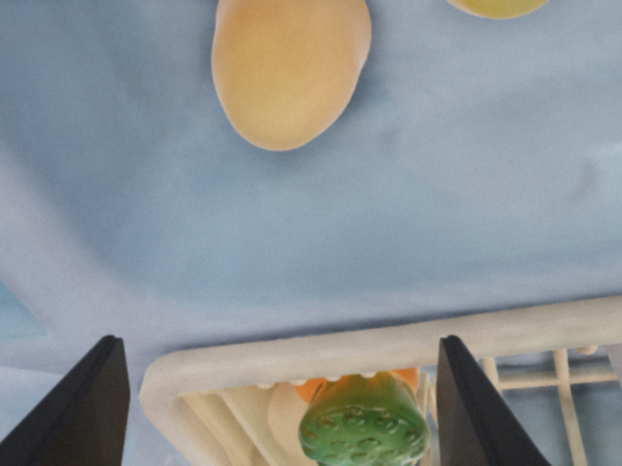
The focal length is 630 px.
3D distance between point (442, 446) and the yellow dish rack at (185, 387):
7 cm
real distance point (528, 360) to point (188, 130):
15 cm
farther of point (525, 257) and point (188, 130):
point (188, 130)
